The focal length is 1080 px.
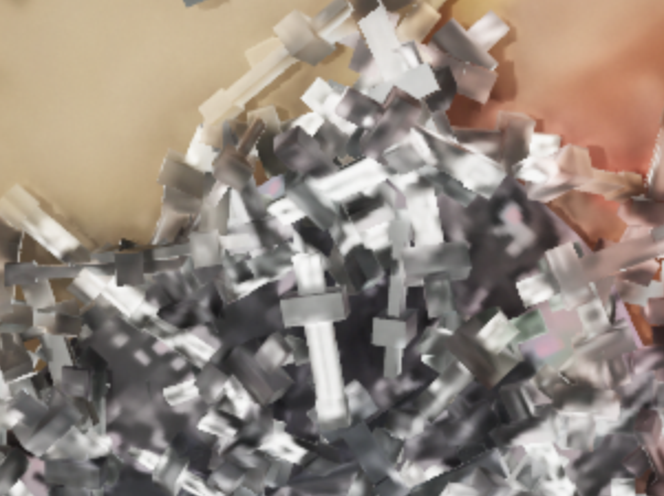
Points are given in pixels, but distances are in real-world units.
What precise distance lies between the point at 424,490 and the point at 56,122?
6.4cm

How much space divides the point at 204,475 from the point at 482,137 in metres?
0.055

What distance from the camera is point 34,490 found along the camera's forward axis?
0.458 ft

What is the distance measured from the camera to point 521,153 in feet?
0.423

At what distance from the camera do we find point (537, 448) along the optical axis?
0.138 m

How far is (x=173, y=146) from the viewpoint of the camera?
12.7 cm

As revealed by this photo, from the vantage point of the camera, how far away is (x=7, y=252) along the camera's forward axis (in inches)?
5.03

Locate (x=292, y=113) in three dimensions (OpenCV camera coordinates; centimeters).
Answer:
(-0.5, -1.6, 12.6)

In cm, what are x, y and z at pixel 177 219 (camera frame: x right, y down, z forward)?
(-1.8, -0.3, 12.7)

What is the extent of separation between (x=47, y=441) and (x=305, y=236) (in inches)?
1.54

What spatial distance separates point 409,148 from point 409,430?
0.132 ft

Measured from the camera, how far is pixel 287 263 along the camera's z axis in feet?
0.416

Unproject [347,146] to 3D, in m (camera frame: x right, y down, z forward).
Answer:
(0.002, -0.011, 0.122)

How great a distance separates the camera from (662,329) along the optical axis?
0.138 meters

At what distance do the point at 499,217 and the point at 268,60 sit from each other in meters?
0.034

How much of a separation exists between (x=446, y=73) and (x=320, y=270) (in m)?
0.026

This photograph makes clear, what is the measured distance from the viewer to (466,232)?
0.131 meters

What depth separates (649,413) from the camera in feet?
0.458
